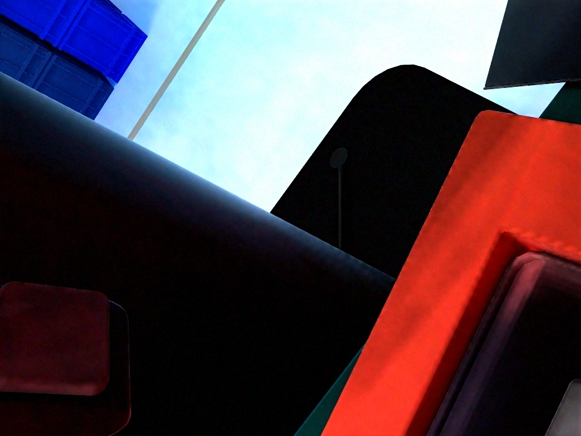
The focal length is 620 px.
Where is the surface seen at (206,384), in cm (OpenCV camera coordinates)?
(-4.0, 8.0, 29.7)

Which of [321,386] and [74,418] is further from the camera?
[321,386]

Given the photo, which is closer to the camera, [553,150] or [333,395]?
[553,150]

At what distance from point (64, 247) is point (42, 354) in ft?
0.47

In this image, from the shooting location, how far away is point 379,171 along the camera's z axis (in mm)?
716

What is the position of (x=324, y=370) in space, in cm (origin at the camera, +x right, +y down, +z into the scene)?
(1.9, 8.6, 34.8)

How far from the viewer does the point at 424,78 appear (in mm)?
721

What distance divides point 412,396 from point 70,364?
0.09 m

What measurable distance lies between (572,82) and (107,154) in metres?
0.19

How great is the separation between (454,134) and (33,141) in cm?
50.2

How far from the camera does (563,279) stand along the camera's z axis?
0.16 m

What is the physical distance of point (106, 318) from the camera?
0.394ft

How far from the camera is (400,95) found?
0.74m

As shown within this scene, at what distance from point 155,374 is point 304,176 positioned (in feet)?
1.79

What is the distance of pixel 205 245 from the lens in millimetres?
298

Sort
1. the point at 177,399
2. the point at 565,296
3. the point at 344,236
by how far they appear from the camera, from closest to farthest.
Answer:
1. the point at 565,296
2. the point at 177,399
3. the point at 344,236

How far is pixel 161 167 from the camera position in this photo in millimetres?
311

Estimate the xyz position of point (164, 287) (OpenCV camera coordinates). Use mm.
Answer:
(-56, 31, 275)

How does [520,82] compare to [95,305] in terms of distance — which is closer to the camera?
[95,305]

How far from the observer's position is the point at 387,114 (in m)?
0.74

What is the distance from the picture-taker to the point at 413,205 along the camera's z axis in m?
0.66

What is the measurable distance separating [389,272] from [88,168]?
17.38 inches

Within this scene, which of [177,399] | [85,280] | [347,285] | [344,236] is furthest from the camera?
[344,236]
